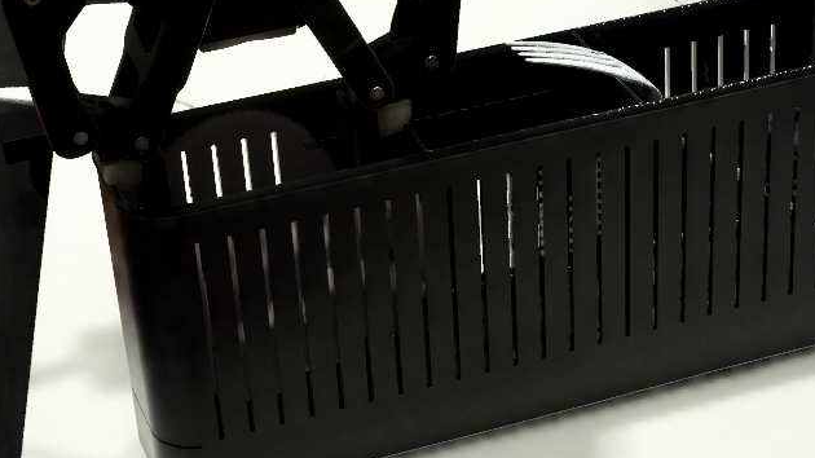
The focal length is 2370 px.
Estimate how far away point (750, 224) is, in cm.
78.2
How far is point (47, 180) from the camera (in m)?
2.31
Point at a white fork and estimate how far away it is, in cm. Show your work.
Location: (554, 56)
Edge pixels: (518, 41), (655, 87)
Size in the image = sqrt((655 - 518)^2 + (87 - 41)^2) = 145 px
Real size: about 4.7 cm
Depth = focal length * real size / size in the image = 2370 * 4.7 / 145 = 76.8 cm
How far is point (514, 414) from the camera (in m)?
0.79
